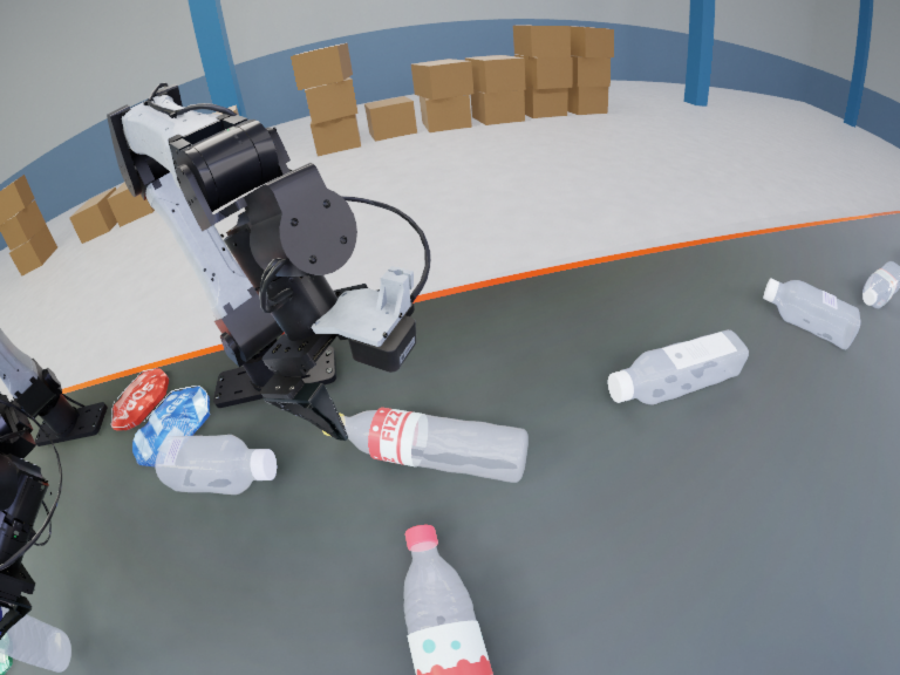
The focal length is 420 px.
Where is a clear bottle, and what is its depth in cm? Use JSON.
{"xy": [496, 461], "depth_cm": 41.6}
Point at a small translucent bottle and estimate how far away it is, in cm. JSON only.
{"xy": [220, 455], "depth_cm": 42.4}
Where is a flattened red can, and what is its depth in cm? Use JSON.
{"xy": [127, 416], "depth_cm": 54.3}
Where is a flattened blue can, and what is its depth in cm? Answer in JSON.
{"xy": [189, 417], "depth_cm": 53.8}
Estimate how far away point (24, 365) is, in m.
0.41
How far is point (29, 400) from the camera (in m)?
0.43
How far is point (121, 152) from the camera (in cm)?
34.1
